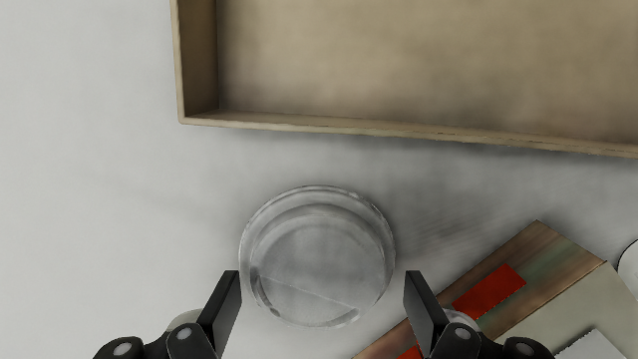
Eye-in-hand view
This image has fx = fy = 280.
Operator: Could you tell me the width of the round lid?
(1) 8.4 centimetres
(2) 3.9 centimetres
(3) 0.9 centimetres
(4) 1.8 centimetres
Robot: (1)
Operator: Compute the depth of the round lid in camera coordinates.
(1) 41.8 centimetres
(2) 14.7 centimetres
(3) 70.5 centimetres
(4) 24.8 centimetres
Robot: (2)
